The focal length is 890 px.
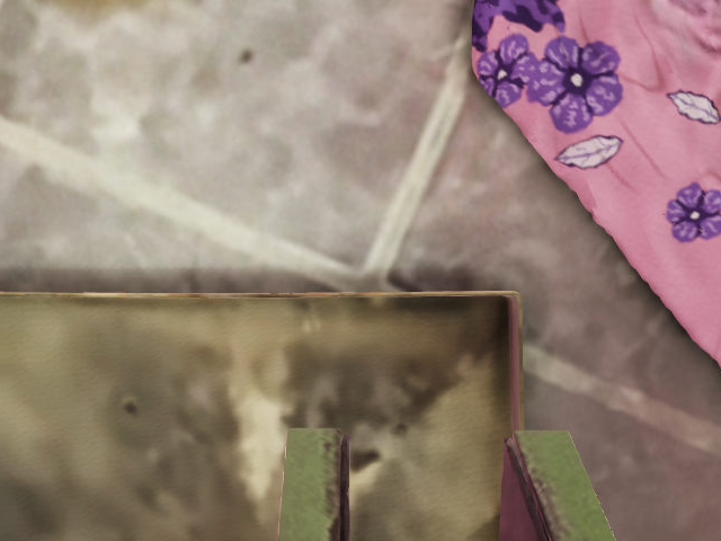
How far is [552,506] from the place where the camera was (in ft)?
0.335

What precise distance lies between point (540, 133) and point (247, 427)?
12.2 cm

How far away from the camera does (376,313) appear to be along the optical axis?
266 millimetres

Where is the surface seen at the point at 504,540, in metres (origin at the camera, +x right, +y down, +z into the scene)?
(0.019, 0.036, 0.121)

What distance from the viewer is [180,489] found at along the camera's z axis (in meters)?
0.264

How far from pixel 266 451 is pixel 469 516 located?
63 millimetres

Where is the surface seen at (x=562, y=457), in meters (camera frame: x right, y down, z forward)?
(0.025, 0.023, 0.113)

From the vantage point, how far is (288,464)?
4.33 inches

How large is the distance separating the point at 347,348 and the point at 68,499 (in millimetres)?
94

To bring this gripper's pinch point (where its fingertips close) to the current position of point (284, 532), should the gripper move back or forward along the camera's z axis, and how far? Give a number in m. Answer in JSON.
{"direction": "back", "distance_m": 0.026}

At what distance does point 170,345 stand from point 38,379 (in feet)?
0.134

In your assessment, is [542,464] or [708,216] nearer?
[542,464]

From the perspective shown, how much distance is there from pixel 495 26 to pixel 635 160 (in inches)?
2.16

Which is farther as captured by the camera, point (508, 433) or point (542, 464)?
point (508, 433)

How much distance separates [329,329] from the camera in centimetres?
26.5

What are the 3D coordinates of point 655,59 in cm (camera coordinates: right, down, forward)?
(8.3, -6.0, 25.4)

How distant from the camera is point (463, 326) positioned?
0.266 meters

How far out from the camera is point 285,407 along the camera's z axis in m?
0.265

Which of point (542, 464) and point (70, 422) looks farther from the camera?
point (70, 422)

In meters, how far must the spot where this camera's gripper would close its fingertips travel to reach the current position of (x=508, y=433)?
0.147

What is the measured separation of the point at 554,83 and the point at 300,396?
0.381 ft

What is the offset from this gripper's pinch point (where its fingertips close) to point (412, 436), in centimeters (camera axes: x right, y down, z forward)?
(0.7, 1.7, 14.2)

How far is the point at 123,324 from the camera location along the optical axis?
0.265m

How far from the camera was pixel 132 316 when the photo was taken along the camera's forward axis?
0.869 feet

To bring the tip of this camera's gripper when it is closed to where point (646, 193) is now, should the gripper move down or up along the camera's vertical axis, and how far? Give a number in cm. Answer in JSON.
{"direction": "up", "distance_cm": 5.4}
